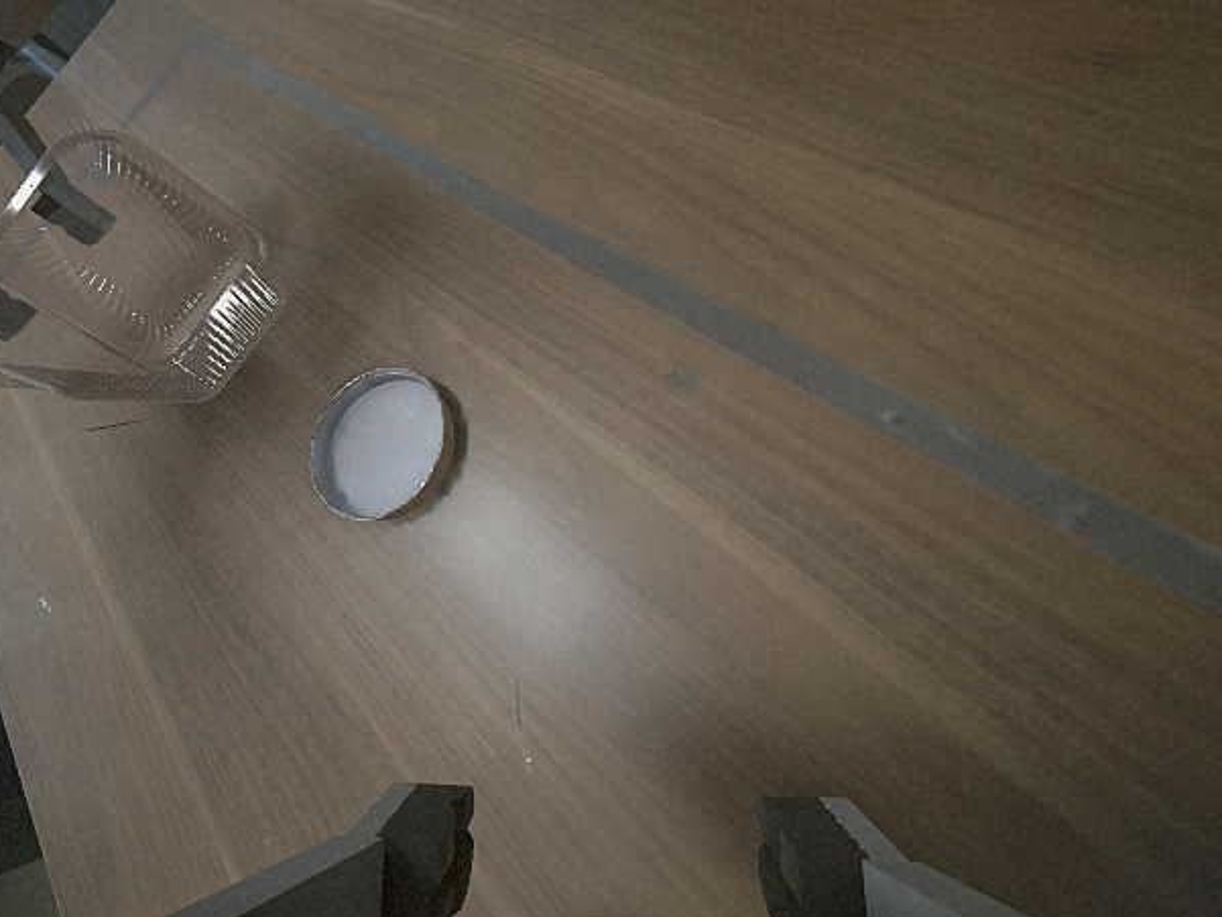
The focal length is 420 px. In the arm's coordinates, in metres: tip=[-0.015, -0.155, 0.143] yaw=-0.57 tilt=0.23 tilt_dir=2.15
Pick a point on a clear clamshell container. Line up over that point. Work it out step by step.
Clear clamshell container: at (27, 306)
Spot straight below the gripper: (659, 692)
Gap right in the image ≈ -0.250 m
Gap up in the image ≈ 0.160 m
Image right, in the arm's axes = (cos(yaw), sin(yaw)) = (cos(-0.57), sin(-0.57)) = (0.842, -0.540)
Image up, in the arm's axes = (-sin(yaw), cos(yaw)) = (0.540, 0.842)
Move = gap right · image right + gap up · image up = -0.250 · (0.842, -0.540) + 0.160 · (0.540, 0.842) = (-0.124, 0.270) m
Goal = tip + move = (-0.015, -0.155) + (-0.124, 0.270) = (-0.139, 0.115) m
Distance to move = √((-0.124)² + 0.270²) = 0.297 m
Lined up to begin with (within 0.02 m)? 0.297 ≥ 0.02, so no
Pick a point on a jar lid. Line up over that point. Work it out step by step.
Jar lid: at (364, 446)
Spot straight below the gripper: (659, 692)
Gap right in the image ≈ -0.161 m
Gap up in the image ≈ 0.121 m
Image right, in the arm's axes = (cos(yaw), sin(yaw)) = (cos(-0.57), sin(-0.57)) = (0.842, -0.540)
Image up, in the arm's axes = (-sin(yaw), cos(yaw)) = (0.540, 0.842)
Move = gap right · image right + gap up · image up = -0.161 · (0.842, -0.540) + 0.121 · (0.540, 0.842) = (-0.070, 0.189) m
Goal = tip + move = (-0.015, -0.155) + (-0.070, 0.189) = (-0.085, 0.034) m
Distance to move = √((-0.070)² + 0.189²) = 0.202 m
Lined up to begin with (within 0.02 m)? 0.202 ≥ 0.02, so no
